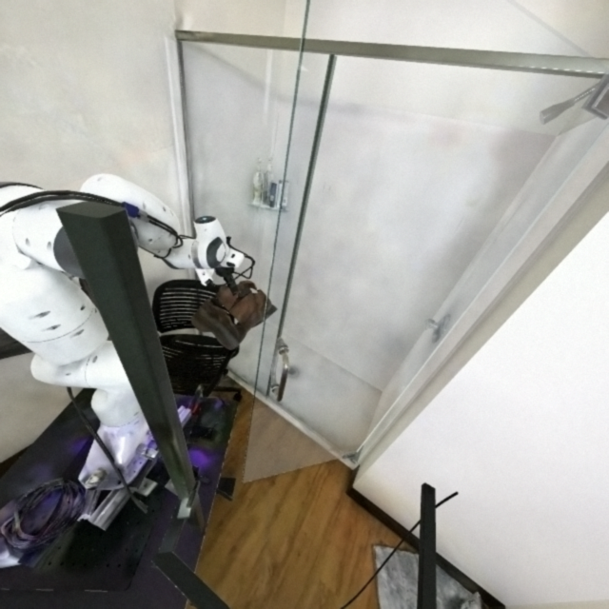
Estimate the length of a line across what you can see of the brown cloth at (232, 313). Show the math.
Actual size: about 22.1 cm
Endpoints: (215, 295), (249, 330)
Size in the image = sqrt((249 - 215)^2 + (330 - 295)^2) = 49 px
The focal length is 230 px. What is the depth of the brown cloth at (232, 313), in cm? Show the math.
Distance = focal length * actual size / size in the image = 230 * 22.1 / 49 = 103.7 cm
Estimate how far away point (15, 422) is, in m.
1.081
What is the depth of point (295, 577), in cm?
108.2
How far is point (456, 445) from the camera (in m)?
0.847
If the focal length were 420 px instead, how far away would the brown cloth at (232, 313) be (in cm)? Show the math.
Distance = focal length * actual size / size in the image = 420 * 22.1 / 49 = 189.4 cm
